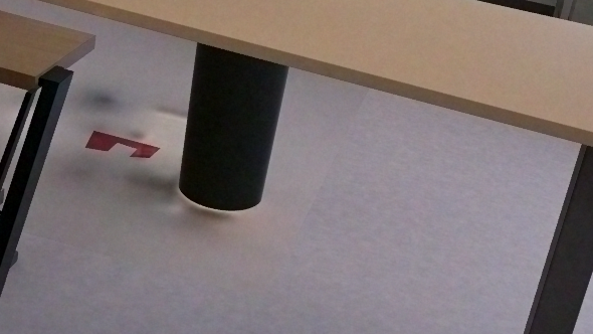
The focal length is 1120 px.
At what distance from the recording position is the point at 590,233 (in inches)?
63.67

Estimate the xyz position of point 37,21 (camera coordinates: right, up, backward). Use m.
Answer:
(-0.263, 0.148, -1.122)

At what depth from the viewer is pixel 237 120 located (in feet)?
8.478

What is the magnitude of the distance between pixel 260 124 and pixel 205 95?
14.6cm

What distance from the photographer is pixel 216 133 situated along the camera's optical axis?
102.48 inches

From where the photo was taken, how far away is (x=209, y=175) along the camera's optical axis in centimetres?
264.9

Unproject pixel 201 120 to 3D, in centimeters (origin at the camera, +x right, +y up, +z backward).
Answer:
(-22.3, 11.0, -261.3)

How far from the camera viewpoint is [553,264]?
164.6cm

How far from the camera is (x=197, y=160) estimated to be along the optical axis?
265.3 centimetres

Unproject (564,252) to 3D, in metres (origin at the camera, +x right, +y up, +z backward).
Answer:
(0.385, -0.122, -1.635)

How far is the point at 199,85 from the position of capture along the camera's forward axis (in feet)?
8.518

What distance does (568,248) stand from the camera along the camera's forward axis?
1632 millimetres

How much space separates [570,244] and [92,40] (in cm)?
82.5

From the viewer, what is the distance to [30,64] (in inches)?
39.69
